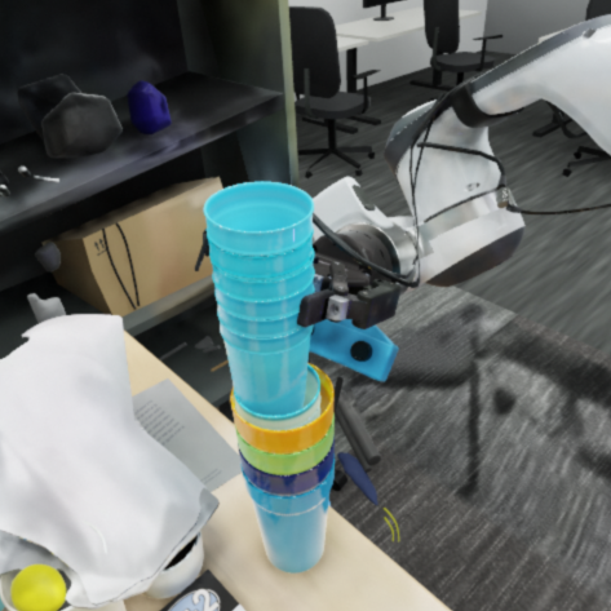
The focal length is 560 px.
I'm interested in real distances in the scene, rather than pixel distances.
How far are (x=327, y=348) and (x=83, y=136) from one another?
86.2 centimetres

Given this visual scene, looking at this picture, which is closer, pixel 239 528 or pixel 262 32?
pixel 239 528

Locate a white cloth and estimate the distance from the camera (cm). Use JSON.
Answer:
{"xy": [31, 486], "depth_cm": 53.5}

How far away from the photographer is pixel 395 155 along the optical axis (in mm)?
569

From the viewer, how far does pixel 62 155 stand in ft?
3.877

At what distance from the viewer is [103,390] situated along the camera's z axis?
649 millimetres

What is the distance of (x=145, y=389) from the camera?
81.2cm

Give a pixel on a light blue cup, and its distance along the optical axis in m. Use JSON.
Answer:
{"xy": [252, 326], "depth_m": 0.387}

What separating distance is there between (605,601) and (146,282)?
58.97 inches

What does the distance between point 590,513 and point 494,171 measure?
1.594m

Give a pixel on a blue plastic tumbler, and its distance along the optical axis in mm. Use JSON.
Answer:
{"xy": [299, 517], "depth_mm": 508}

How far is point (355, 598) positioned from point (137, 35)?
1461 millimetres

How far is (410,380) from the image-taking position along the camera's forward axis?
2.275m

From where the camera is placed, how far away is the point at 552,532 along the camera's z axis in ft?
5.563

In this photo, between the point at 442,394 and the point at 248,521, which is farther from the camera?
the point at 442,394

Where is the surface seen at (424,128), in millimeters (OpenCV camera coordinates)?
(115, -171, 541)

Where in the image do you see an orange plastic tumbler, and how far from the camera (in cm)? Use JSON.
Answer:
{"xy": [260, 437], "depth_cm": 44.2}

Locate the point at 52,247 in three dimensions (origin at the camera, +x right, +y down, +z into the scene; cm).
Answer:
(-54.9, -12.6, 119.7)

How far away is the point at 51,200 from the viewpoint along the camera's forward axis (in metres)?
1.072

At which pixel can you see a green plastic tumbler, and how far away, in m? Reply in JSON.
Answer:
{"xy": [297, 466], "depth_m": 0.461}

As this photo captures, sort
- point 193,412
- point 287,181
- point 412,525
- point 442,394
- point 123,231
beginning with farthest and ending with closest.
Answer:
1. point 442,394
2. point 412,525
3. point 287,181
4. point 123,231
5. point 193,412

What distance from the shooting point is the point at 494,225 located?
1.761ft
